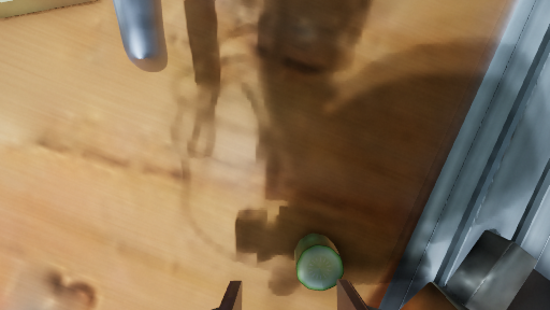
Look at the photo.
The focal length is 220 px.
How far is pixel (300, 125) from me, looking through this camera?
It's 18cm away.

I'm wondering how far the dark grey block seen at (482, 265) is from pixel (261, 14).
My estimate is 26cm.

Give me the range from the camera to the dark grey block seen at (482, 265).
17cm from the camera.

